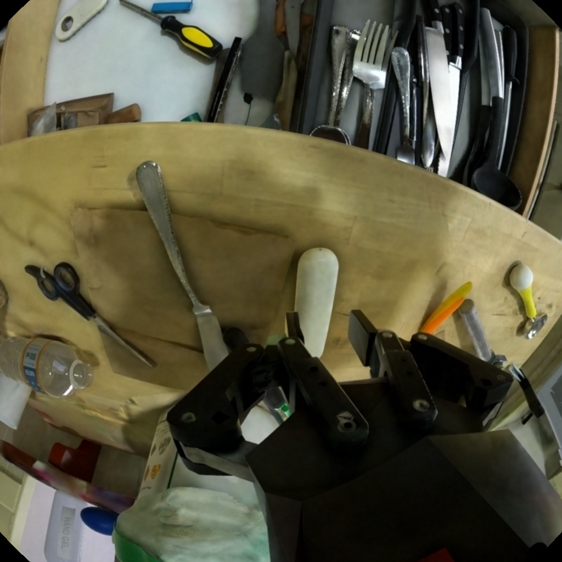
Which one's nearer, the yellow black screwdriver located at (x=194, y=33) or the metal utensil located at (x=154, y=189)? The metal utensil
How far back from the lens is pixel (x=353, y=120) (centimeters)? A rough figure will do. Approximately 28 cm
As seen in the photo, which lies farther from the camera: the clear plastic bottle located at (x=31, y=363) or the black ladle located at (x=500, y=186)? The black ladle
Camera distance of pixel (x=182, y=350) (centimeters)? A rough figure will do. Approximately 23 cm
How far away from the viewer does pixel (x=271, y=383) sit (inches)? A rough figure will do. Approximately 5 in
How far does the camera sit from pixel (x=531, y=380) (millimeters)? Approximately 525 mm
